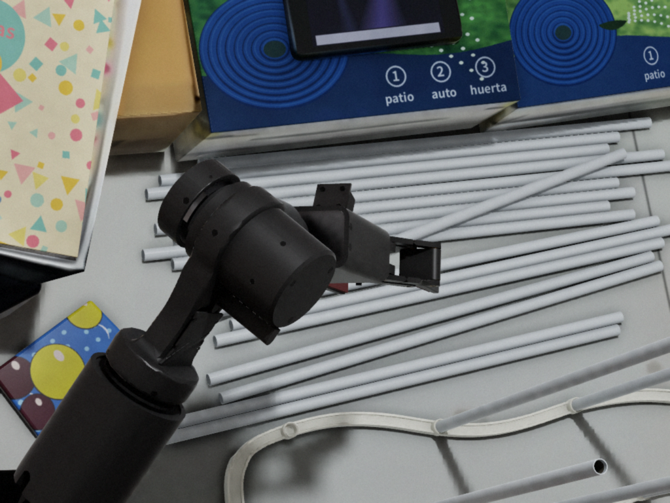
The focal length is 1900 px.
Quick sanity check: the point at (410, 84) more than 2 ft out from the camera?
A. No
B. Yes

B

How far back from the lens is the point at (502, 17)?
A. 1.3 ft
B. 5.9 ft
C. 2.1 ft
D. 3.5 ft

B

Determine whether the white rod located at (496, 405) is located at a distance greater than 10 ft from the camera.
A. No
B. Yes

A

